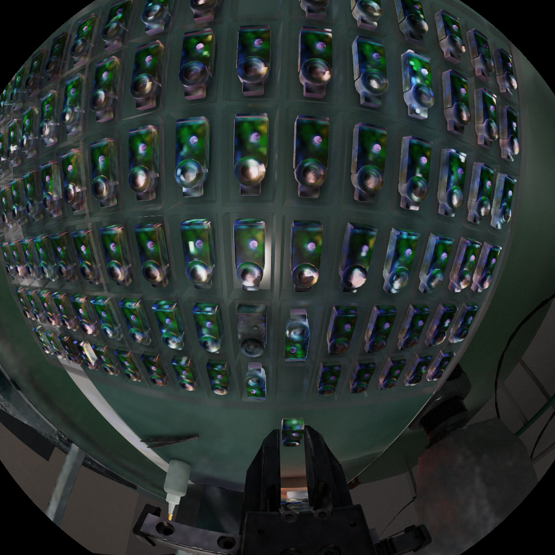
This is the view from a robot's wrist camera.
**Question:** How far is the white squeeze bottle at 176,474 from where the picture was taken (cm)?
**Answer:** around 23.0 centimeters

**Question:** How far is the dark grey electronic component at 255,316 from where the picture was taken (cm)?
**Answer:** around 10.8 centimeters

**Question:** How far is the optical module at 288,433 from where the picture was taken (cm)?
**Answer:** around 11.3 centimeters

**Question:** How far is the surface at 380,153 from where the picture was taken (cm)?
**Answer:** around 7.6 centimeters

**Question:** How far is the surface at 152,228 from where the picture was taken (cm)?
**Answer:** around 8.9 centimeters

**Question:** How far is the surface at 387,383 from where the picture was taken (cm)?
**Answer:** around 13.7 centimeters

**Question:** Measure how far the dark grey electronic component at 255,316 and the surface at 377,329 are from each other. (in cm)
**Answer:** around 6.7 centimeters

